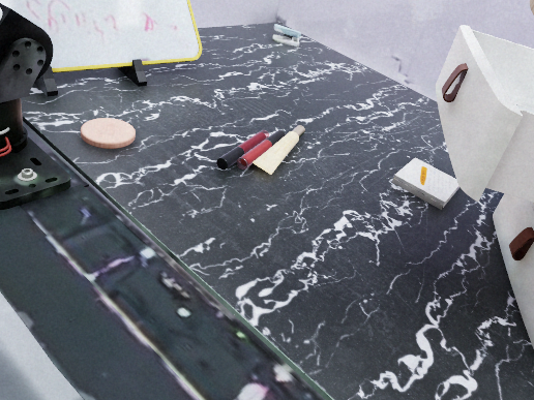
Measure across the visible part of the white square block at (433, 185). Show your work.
Real span ≈ 7.8 cm
Opposite edges: (402, 168), (452, 196)
Span in pixels = √((452 − 402)² + (196 − 168)²) = 57 px
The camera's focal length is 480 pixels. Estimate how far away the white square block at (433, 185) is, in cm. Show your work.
Depth = focal length × real span ÷ span in pixels = 480 × 7.8 ÷ 57 = 65.7 cm
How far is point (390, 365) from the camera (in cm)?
40.1
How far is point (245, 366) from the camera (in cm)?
36.8
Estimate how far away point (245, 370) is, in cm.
36.5
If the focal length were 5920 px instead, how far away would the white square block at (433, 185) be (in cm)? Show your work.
Depth = focal length × real span ÷ span in pixels = 5920 × 7.8 ÷ 57 = 810.1 cm
